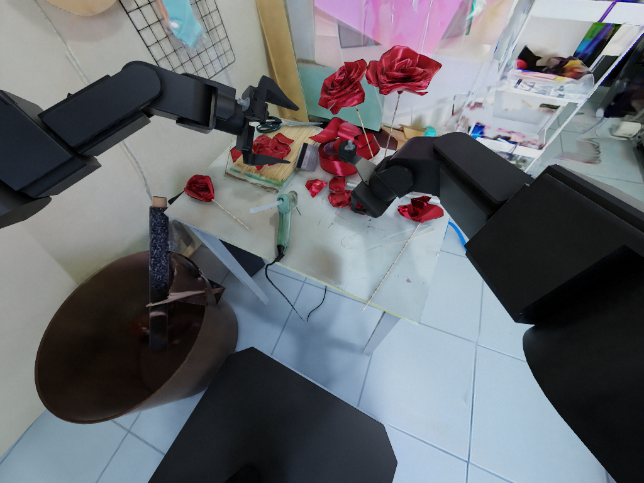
Q: Hey, which is nearer the camera, the speckled dark roll located at 160,250 or the red rose located at 346,82?
[A] the red rose
[B] the speckled dark roll
A: [A]
Q: how far away is the green hot glue gun located at 283,205 from the camera in this shot
[A] 21.9 cm
[B] 44.9 cm
[C] 92.1 cm
A: [B]
Q: As seen in the photo, which lies farther from the camera: point 443,325 or point 180,25?
[A] point 443,325
[B] point 180,25
A: [A]
Q: Which has the larger distance to the camera, point 305,371 or point 551,158?
[A] point 305,371
[B] point 551,158
A: [B]
Q: What is the distance between the camera and point 592,471?
[A] 313.6 cm
[B] 158.0 cm
[C] 79.6 cm
[D] 40.1 cm
A: [C]
Q: How far does point 329,326 lie from the point of view of this shot?
[A] 109.6 cm
[B] 76.1 cm
[C] 157.9 cm
[D] 52.8 cm
A: [A]
